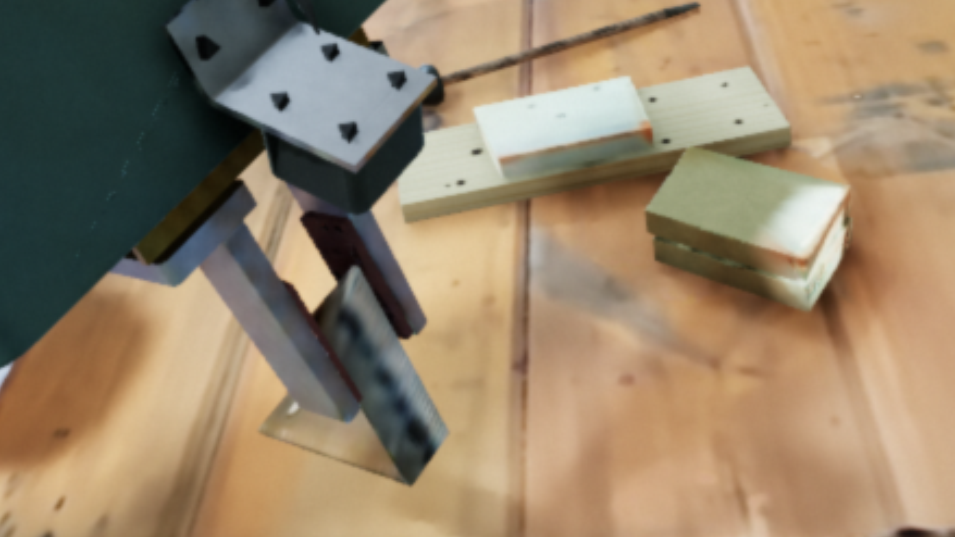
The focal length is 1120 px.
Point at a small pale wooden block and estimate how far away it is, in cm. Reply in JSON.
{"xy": [531, 125], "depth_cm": 52.0}
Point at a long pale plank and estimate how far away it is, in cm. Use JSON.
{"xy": [690, 109], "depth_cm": 52.5}
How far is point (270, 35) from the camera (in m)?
0.225
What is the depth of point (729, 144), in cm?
50.1
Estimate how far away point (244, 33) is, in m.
0.220
